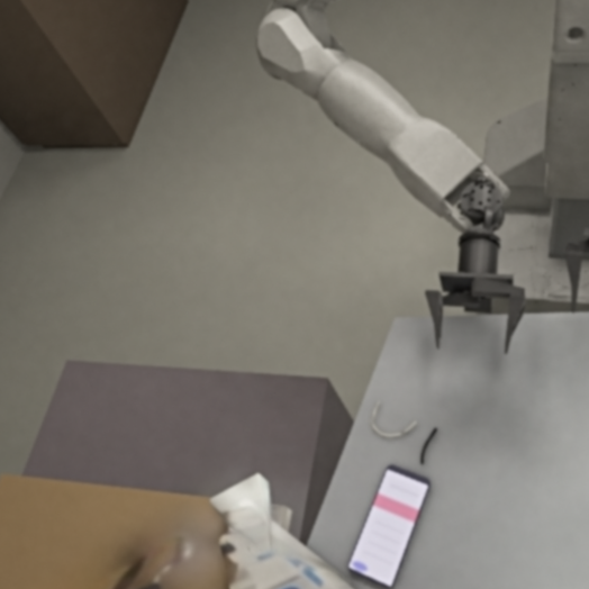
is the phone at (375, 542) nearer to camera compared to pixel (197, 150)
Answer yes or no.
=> Yes
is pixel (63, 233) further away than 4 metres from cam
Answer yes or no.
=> No
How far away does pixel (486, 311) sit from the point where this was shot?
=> From where the picture was taken, pixel (486, 311) is about 0.98 metres away.
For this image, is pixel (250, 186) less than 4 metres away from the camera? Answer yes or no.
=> Yes
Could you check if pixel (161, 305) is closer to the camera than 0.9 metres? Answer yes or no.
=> No
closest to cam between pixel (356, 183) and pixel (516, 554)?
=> In the depth comparison of pixel (356, 183) and pixel (516, 554), the closer one is pixel (516, 554).
